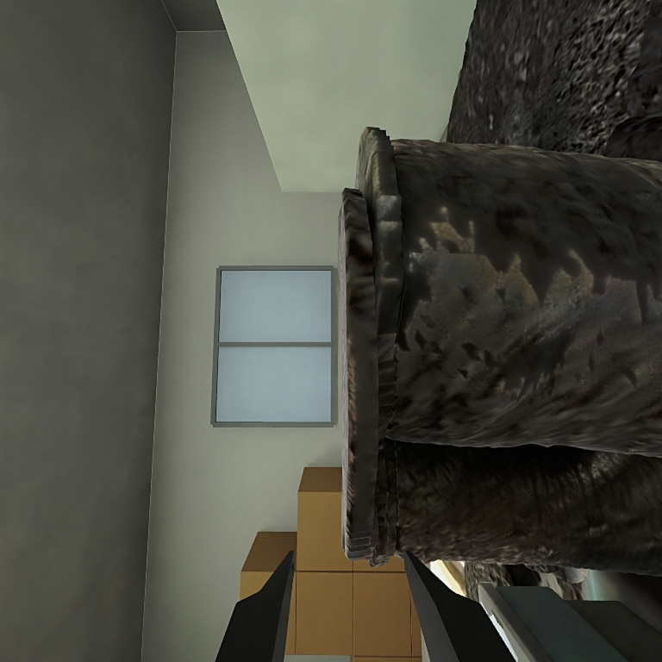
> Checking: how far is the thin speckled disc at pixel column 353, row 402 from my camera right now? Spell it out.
Eighty-seven millimetres.
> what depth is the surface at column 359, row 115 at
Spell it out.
Nine hundred fifteen millimetres.
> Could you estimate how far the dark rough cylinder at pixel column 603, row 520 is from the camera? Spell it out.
Two hundred ninety-two millimetres.
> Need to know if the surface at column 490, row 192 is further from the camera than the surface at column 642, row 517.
Nope.
